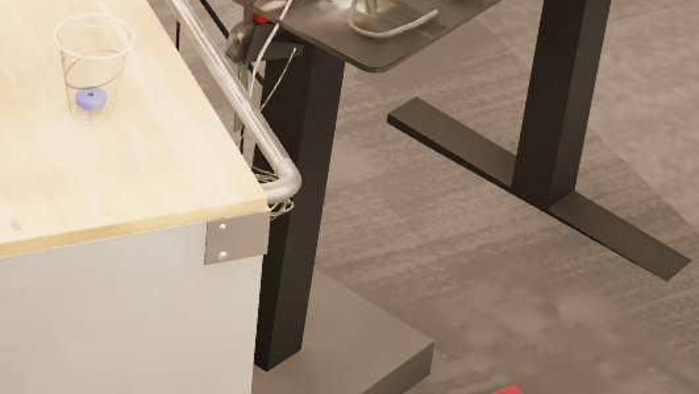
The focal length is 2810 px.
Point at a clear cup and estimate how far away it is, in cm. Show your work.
Location: (94, 78)
Edges: (94, 13), (94, 123)
Apparent size = 123 - 13 = 110 px
Actual size ≈ 13.0 cm
Depth = focal length · actual size / apparent size = 2810 · 13.0 / 110 = 332.1 cm
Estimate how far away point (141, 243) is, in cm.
319.7
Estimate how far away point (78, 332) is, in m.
3.236
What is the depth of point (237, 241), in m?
3.252
